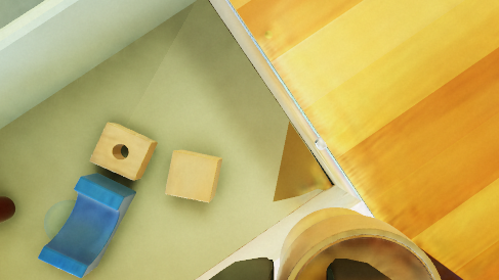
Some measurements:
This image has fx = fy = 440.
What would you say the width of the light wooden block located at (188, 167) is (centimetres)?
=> 3.2 centimeters wide.
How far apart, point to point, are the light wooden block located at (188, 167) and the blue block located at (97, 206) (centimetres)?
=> Estimated: 6.9 centimeters.
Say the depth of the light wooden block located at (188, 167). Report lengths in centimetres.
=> It's about 28.0 centimeters away.
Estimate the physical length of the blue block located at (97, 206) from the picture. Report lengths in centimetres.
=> I'd say 6.5 centimeters.
